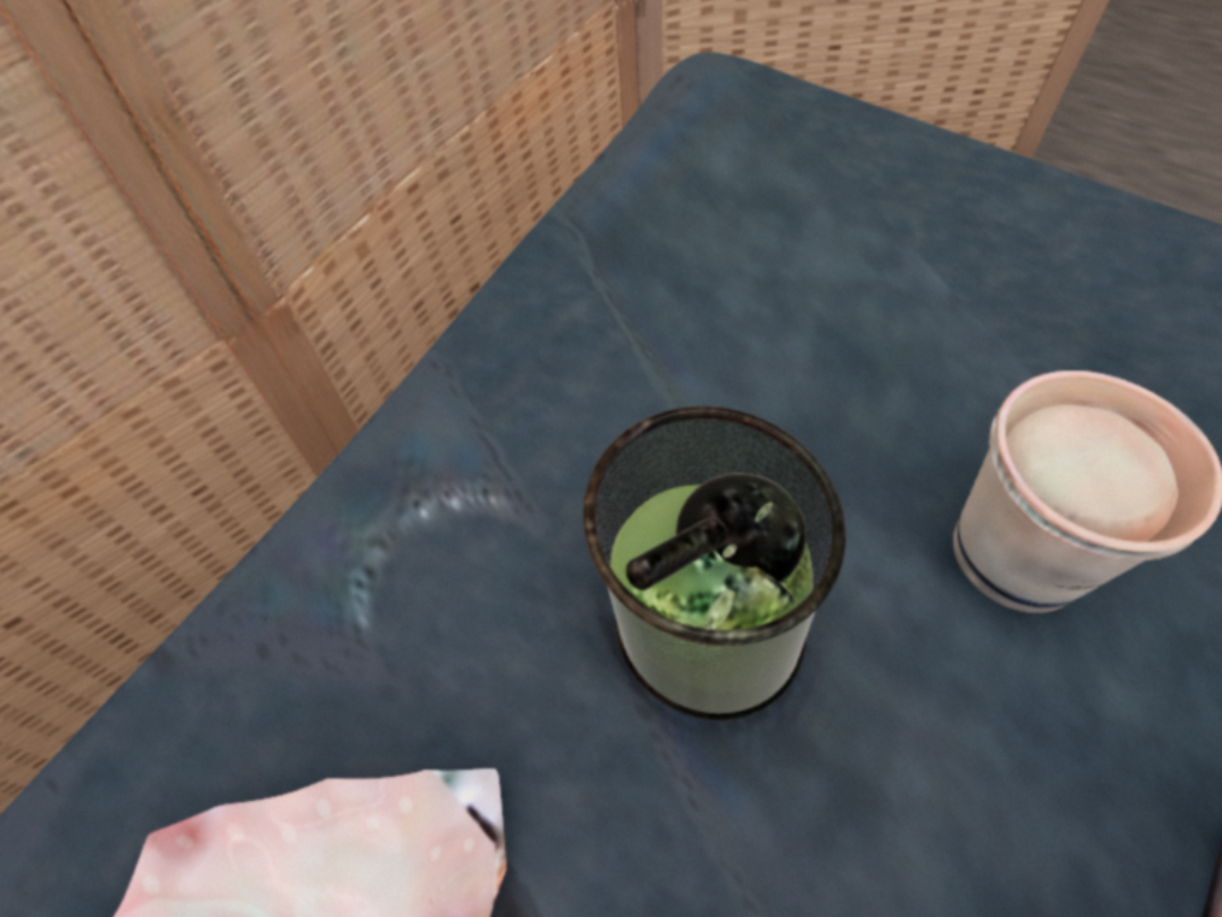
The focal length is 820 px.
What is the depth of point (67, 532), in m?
0.646
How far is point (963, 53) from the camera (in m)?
0.901
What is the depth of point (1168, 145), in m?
1.550
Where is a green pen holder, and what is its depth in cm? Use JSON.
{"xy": [682, 664], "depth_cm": 30.2}
